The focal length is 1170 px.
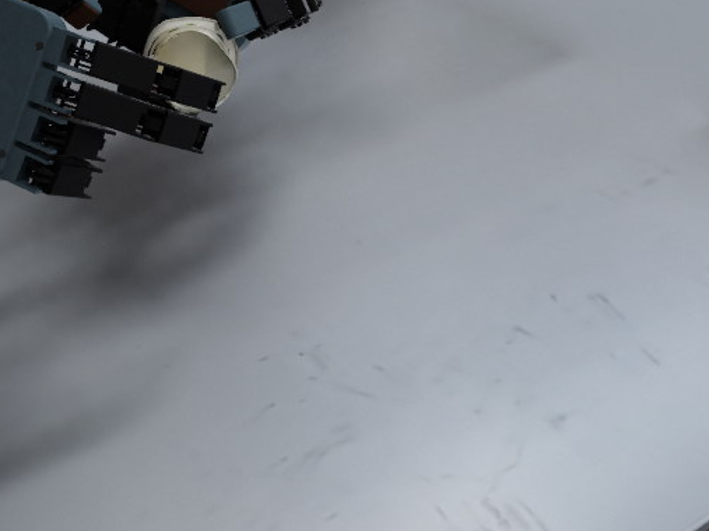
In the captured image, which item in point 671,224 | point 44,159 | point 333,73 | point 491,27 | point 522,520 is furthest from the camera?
point 491,27

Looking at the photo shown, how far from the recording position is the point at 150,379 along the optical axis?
0.881 meters

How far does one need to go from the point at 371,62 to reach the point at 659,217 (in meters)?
0.315

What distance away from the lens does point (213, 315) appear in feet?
3.042

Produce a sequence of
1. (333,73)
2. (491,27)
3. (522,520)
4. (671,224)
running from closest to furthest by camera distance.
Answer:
1. (522,520)
2. (671,224)
3. (333,73)
4. (491,27)

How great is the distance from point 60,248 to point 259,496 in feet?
0.903

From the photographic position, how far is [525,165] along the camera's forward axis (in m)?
1.086

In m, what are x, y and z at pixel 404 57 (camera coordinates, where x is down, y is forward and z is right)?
(-0.206, 1.164, 0.050)

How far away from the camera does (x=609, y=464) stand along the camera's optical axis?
888mm

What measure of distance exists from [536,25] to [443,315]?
0.411m

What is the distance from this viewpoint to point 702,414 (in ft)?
3.050

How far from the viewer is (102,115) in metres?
0.690

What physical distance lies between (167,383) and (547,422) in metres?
0.292

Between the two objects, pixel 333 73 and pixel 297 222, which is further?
pixel 333 73

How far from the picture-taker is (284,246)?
98.3 cm

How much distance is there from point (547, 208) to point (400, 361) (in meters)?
0.227

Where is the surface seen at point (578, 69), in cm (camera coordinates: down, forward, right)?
(-19.9, 118.8, 22.6)

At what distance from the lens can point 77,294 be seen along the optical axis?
3.027 feet

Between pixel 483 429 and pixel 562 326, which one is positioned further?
pixel 562 326

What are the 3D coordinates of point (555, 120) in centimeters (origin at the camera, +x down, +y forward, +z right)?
(-13.9, 113.3, 19.4)

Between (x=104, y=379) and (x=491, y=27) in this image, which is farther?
(x=491, y=27)

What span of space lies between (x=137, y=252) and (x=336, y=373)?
196 millimetres

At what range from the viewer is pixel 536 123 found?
1126mm
